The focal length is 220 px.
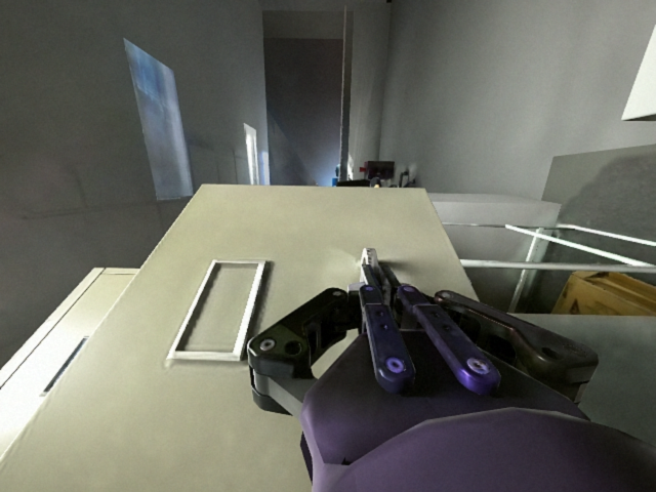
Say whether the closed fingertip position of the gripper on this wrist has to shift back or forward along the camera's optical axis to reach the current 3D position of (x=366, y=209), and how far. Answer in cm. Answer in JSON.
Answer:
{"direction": "forward", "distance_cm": 9.0}

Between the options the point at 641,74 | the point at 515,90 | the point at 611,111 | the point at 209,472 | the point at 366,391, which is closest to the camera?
the point at 366,391

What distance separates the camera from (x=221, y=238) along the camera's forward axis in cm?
22.7

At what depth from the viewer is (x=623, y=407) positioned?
1.058 ft

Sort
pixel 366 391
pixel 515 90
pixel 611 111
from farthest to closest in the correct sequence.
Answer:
pixel 515 90 → pixel 611 111 → pixel 366 391

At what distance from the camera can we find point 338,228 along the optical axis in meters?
0.238

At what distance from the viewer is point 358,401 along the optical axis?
0.207 feet

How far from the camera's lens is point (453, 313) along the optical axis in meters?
0.114

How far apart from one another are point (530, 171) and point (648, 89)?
1458 mm

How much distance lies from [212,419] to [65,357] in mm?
435

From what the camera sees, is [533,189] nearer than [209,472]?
No

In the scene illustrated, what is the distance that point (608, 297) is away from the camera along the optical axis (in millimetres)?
770

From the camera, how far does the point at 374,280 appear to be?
0.139 m

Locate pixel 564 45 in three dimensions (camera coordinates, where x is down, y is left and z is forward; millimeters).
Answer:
(-995, -1173, 1079)

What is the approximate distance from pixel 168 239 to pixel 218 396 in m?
0.166

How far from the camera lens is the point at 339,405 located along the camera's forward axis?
2.44 inches

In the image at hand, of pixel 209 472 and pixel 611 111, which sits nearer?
pixel 209 472

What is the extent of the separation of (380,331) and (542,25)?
80.01 inches

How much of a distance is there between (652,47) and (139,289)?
1.451 ft

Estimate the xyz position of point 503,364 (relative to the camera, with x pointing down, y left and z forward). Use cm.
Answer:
(4.2, -6.2, 7.7)

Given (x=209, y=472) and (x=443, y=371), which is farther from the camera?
(x=209, y=472)

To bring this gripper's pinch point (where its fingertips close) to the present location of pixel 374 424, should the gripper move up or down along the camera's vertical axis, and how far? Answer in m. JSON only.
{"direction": "down", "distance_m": 0.023}

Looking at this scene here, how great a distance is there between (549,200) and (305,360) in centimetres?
159.7

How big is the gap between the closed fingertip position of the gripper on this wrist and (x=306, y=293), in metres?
0.057

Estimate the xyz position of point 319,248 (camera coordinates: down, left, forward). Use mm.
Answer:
(3, 9, 218)

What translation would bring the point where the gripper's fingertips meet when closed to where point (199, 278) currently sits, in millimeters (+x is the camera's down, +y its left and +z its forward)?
(5, 150, 24)

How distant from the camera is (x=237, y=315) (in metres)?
0.171
